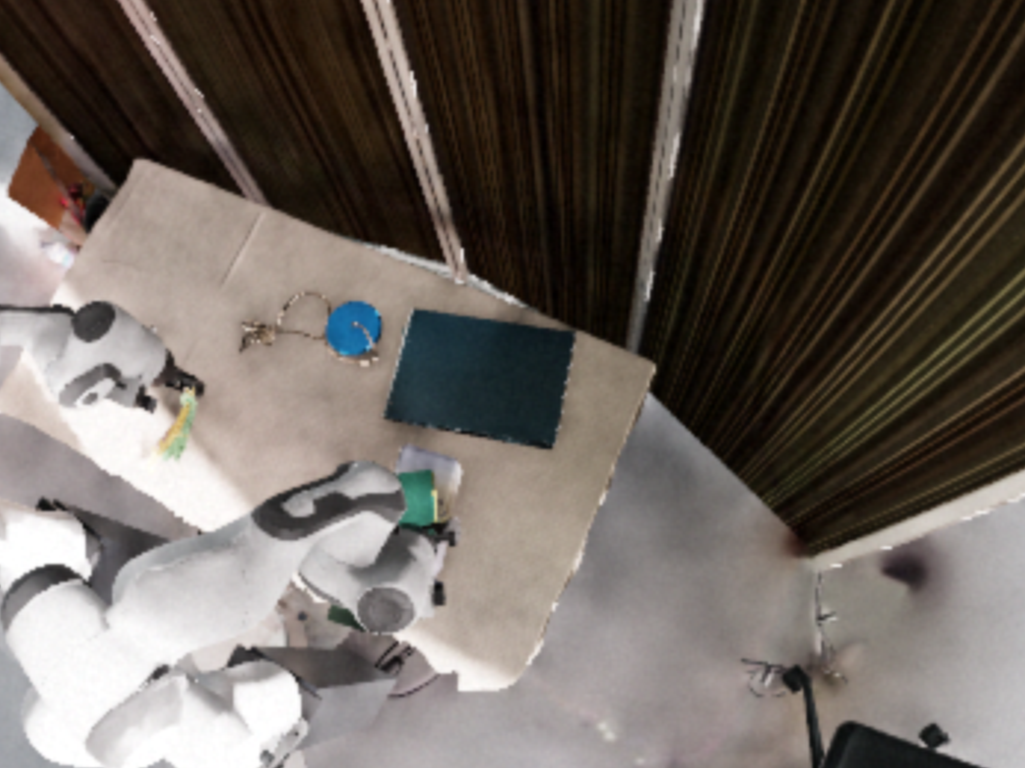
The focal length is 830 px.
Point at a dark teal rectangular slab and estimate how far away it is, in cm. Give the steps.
Pixel: (444, 358)
Edge pixels: (396, 360), (563, 391)
Span in the image = √((563 − 396)² + (391 − 360)²) = 170 px
Physical span ≈ 30.0 cm
Depth = focal length × physical span ÷ span in the image = 830 × 30.0 ÷ 170 = 146.5 cm
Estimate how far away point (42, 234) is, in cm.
243.4
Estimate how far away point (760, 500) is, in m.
2.003
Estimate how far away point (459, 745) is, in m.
1.836
